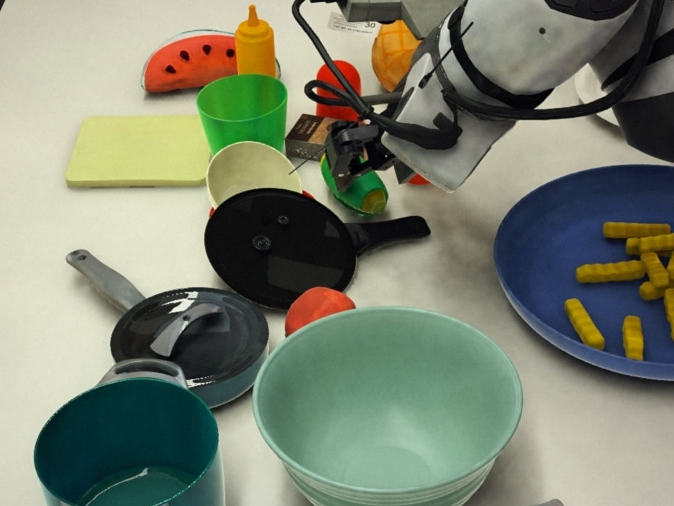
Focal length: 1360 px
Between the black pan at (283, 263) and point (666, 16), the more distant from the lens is the black pan at (283, 263).
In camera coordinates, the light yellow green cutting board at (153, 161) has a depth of 1.20 m.
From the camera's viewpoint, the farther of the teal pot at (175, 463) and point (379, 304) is point (379, 304).
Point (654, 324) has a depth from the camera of 1.01 m.
